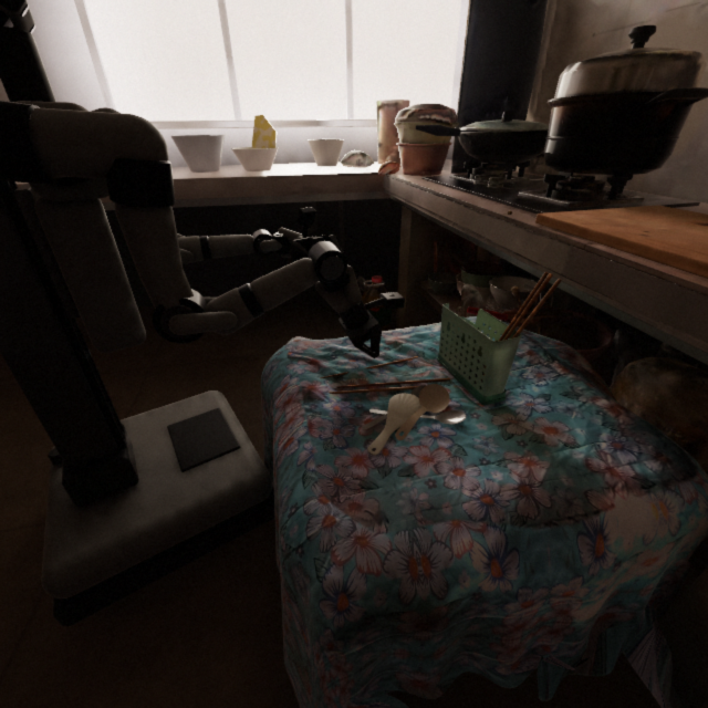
Is the surface at 55,479 more in the foreground than the wooden cutting board seen at 660,239?
Answer:
nope
How far away from the viewer does the bowl seen at 204,147 sit (mm)? Just the number.
Answer:
1665
Between the black wok seen at 498,145 and the green plastic utensil holder seen at 474,346, which is nearer the lens?
Answer:
green plastic utensil holder
From the camera's point of view, which is nearer: the surface at 93,183 or the steamer pot seen at 613,111?
Answer:
surface at 93,183
